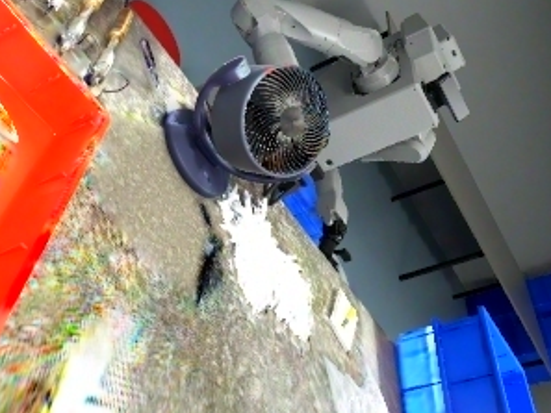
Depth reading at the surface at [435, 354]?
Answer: 1.85 meters
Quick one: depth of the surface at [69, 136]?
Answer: 0.86 meters
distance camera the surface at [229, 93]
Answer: 1.09 meters
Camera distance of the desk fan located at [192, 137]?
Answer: 1.18 meters
